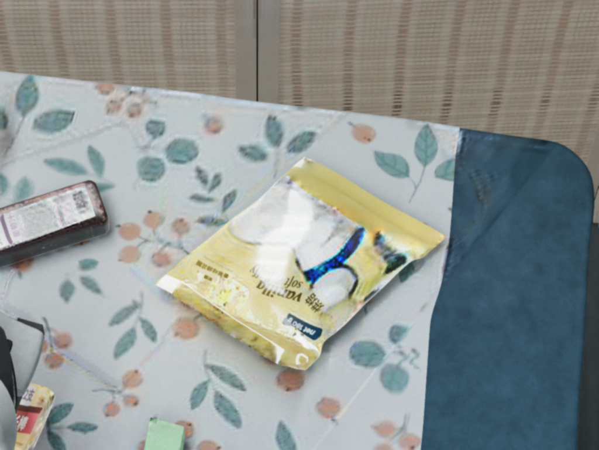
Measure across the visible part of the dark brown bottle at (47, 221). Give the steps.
True size ~ 6.1 cm
Endpoints: (39, 195), (56, 249)
Apparent size = sqrt((56 - 39)**2 + (249 - 195)**2) = 57 px
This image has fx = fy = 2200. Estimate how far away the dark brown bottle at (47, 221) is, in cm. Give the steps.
Depth = focal length * true size / apparent size = 2200 * 6.1 / 57 = 235.4 cm
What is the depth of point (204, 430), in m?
2.27
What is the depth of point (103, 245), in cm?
235.3
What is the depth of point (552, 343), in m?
2.32
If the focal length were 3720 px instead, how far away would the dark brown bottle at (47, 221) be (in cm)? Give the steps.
Depth = focal length * true size / apparent size = 3720 * 6.1 / 57 = 398.1 cm
